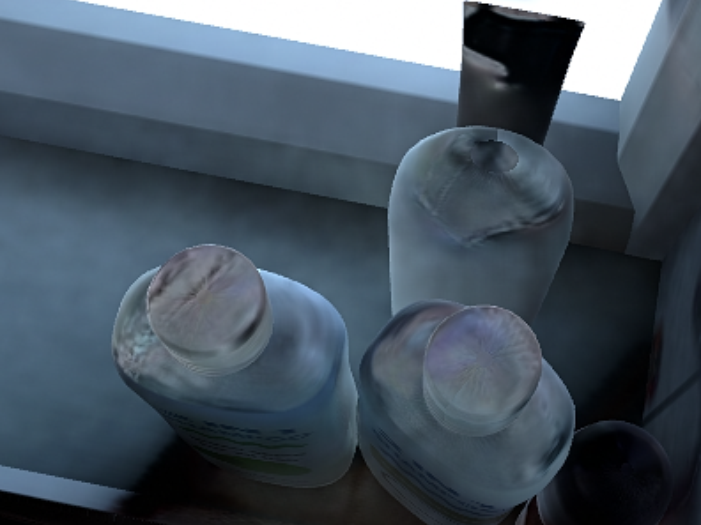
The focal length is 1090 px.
Q: So how far away from us is the point at (432, 377) in this picture?
A: 26.7 centimetres
Q: I want to know how far the shampoo bottles located at (220, 324) is from the point at (278, 453).
A: 10.5 centimetres
Q: how far away is the shampoo bottles located at (220, 324) from the camera in this shot
A: 27.4 centimetres
Q: Find the depth of the shampoo bottle located at (425, 433).
A: 29.4 centimetres
Q: Camera-to-point at (480, 216) range?
A: 31.9 centimetres
